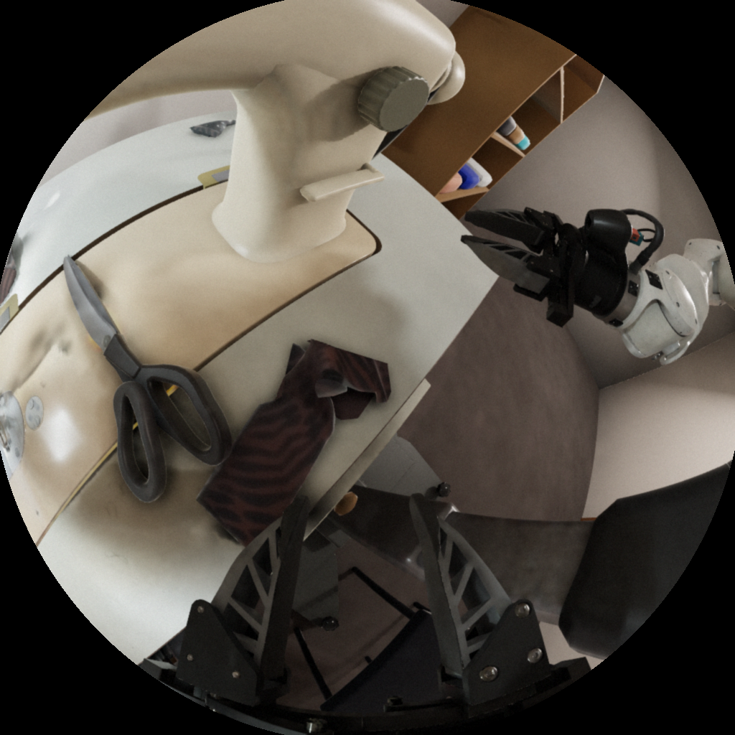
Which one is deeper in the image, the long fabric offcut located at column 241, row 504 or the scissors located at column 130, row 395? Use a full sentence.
Comparing the scissors located at column 130, row 395 with the long fabric offcut located at column 241, row 504, the object at greater depth is the long fabric offcut.

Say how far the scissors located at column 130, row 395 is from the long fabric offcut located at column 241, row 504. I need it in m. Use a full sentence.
The vector from the scissors located at column 130, row 395 to the long fabric offcut located at column 241, row 504 has a length of 0.094 metres.

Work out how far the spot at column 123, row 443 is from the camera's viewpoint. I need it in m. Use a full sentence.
The range from the camera to the spot at column 123, row 443 is 0.100 metres.

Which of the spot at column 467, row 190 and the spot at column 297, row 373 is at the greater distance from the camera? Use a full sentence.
Seen from the camera, of the spot at column 467, row 190 and the spot at column 297, row 373 the further one is the spot at column 467, row 190.

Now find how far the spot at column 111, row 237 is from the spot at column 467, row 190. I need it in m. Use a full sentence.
Between the spot at column 467, row 190 and the spot at column 111, row 237, the distance is 1.551 metres.

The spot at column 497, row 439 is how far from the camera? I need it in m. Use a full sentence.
The camera depth at the spot at column 497, row 439 is 1.298 metres.

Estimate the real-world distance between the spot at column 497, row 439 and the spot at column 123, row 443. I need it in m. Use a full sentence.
A straight line from the spot at column 497, row 439 to the spot at column 123, row 443 would be 1.526 metres long.

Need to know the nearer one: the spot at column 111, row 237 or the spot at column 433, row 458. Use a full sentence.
Between the spot at column 433, row 458 and the spot at column 111, row 237, the nearer to the camera turns out to be the spot at column 111, row 237.

